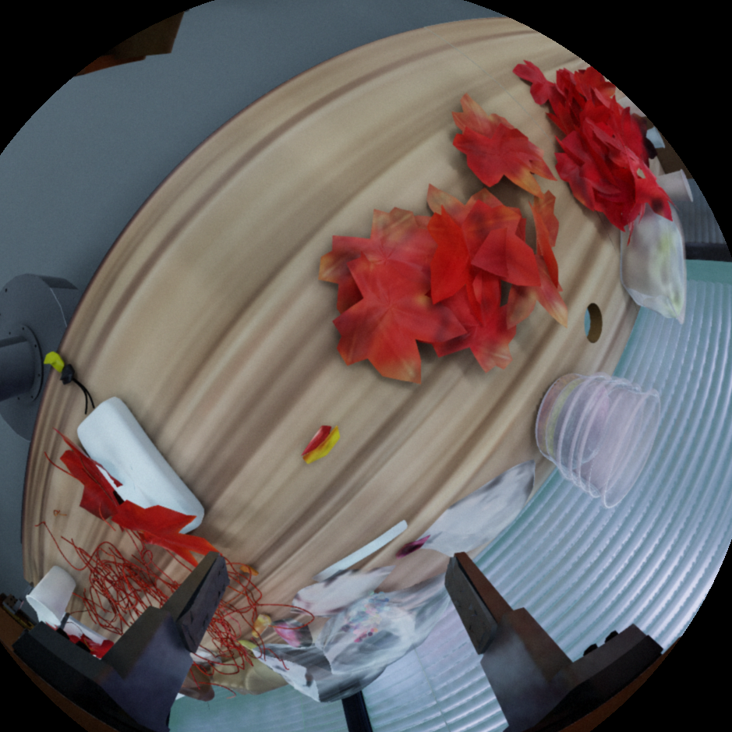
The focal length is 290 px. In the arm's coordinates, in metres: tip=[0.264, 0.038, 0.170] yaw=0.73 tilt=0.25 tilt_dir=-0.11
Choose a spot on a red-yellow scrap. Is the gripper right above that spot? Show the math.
Red-yellow scrap: pixel (316, 453)
Where the gripper would land: (306, 422)
Error right in the image ≈ 0.007 m
Error up in the image ≈ -0.029 m
Image right, in the arm's axes = (cos(yaw), sin(yaw)) = (cos(0.73), sin(0.73)) = (0.745, 0.667)
Image up, in the arm's axes = (-sin(yaw), cos(yaw)) = (-0.667, 0.745)
Move = error right × image right + error up × image up = 0.007 × (0.745, 0.667) + (-0.029) × (-0.667, 0.745) = (0.025, -0.017) m
Target = tip + move = (0.264, 0.038) + (0.025, -0.017) = (0.289, 0.021) m
Length of the move = √(0.025² + (-0.017)²) = 0.030 m
Lined up (within 0.02 m)? 0.030 ≥ 0.02, so no
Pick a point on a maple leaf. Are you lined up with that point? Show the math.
Maple leaf: pixel (374, 333)
Where the gripper would land: (306, 422)
Error right in the image ≈ 0.054 m
Error up in the image ≈ 0.080 m
Image right, in the arm's axes = (cos(yaw), sin(yaw)) = (cos(0.73), sin(0.73)) = (0.745, 0.667)
Image up, in the arm's axes = (-sin(yaw), cos(yaw)) = (-0.667, 0.745)
Move = error right × image right + error up × image up = 0.054 × (0.745, 0.667) + 0.080 × (-0.667, 0.745) = (-0.013, 0.096) m
Target = tip + move = (0.264, 0.038) + (-0.013, 0.096) = (0.251, 0.134) m
Length of the move = √((-0.013)² + 0.096²) = 0.097 m
Lined up (within 0.02 m)? 0.097 ≥ 0.02, so no
